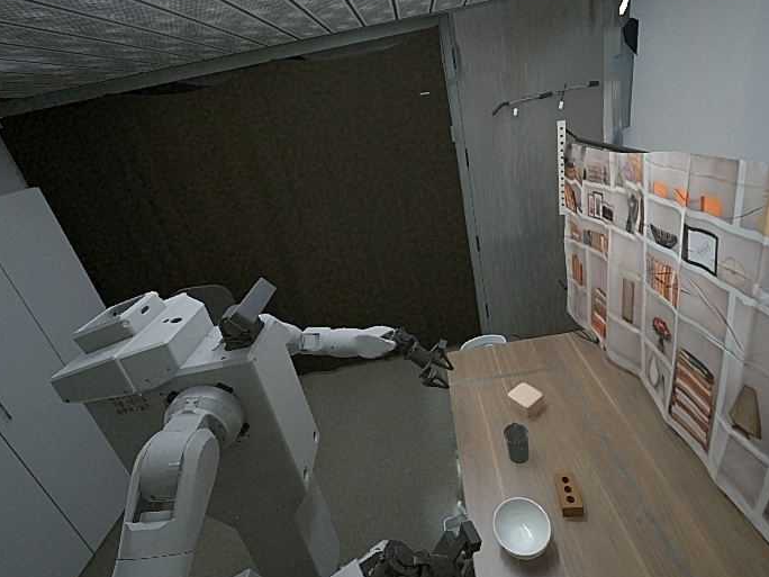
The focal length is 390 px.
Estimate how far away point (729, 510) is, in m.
0.987
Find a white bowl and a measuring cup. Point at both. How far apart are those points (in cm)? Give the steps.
White bowl: pixel (530, 524), depth ≈ 102.8 cm
Measuring cup: pixel (516, 430), depth ≈ 124.2 cm
Difference across the image ≈ 15.3 cm
Depth difference = 124.2 - 102.8 = 21.4 cm
Total distance = √(difference across the image² + depth difference²) = √(15.3² + 21.4²) = 26.3 cm
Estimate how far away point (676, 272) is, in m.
1.067
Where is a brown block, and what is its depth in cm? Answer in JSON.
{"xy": [568, 483], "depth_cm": 108.8}
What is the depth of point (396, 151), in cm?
260.7
